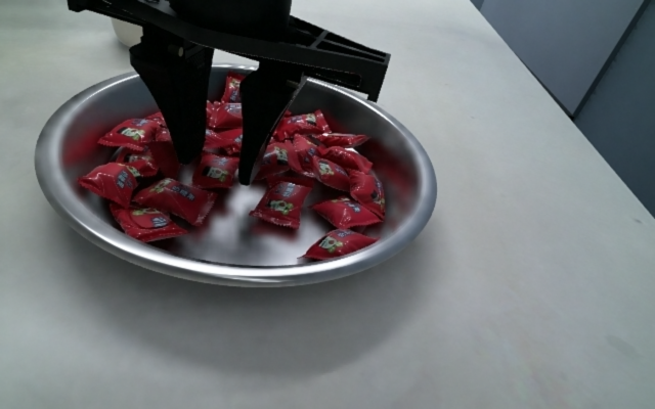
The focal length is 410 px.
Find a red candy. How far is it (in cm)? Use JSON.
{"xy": [222, 175], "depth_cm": 25.5}
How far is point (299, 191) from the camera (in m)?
0.257
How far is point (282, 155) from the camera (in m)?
0.278
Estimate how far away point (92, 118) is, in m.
0.255
